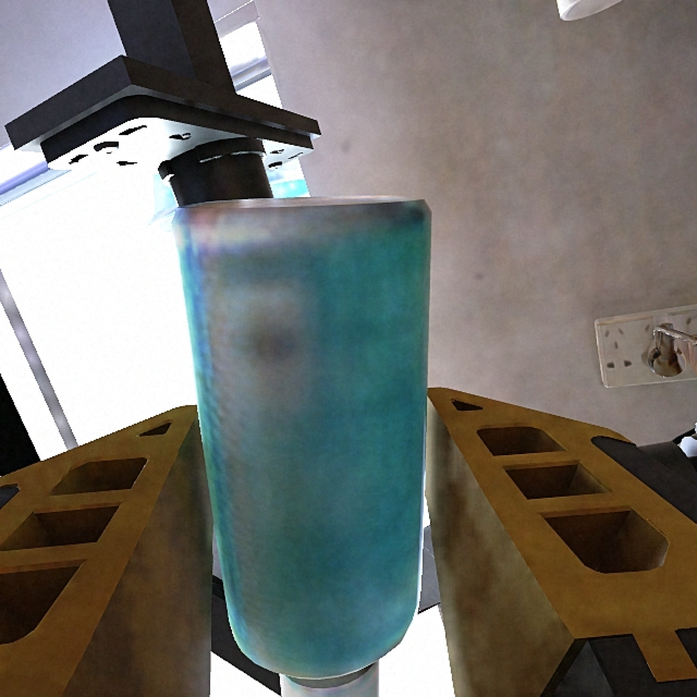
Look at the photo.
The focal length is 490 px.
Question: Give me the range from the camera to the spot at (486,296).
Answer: It's about 58.8 centimetres away.

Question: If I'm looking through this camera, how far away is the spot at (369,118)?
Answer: Looks like 57.3 centimetres.

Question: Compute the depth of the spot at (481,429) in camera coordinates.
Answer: The camera is 7.8 centimetres from the spot at (481,429).

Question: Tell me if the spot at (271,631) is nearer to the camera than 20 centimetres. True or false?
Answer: true

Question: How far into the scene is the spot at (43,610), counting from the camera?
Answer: It's 5.6 centimetres away.

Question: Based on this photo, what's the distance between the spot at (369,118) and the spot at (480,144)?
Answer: About 13.4 centimetres apart.

